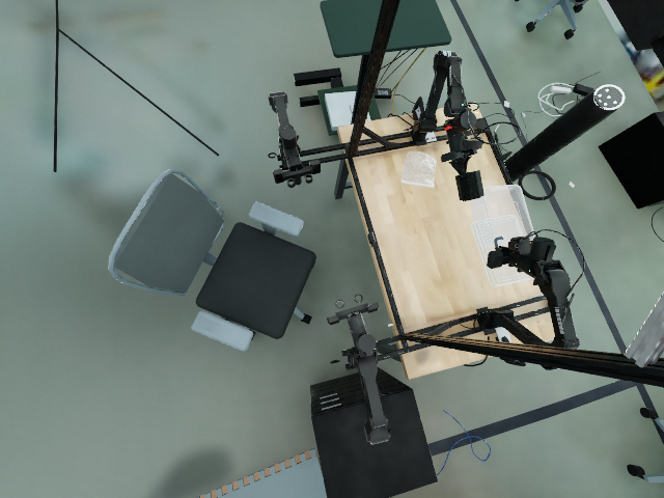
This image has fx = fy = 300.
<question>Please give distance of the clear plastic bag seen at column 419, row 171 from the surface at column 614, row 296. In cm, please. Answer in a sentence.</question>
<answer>A straight line from the clear plastic bag seen at column 419, row 171 to the surface at column 614, row 296 would be 196 centimetres long.</answer>
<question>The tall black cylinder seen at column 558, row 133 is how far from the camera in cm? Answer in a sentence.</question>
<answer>From the viewpoint of this photo, the tall black cylinder seen at column 558, row 133 is 161 centimetres away.</answer>
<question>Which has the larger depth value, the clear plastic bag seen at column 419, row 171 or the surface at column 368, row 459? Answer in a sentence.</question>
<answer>Out of the clear plastic bag seen at column 419, row 171 and the surface at column 368, row 459, the one further from the camera is the clear plastic bag seen at column 419, row 171.</answer>
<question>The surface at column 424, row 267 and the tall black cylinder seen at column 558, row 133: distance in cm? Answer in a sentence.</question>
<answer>The direct distance between the surface at column 424, row 267 and the tall black cylinder seen at column 558, row 133 works out to 112 centimetres.</answer>
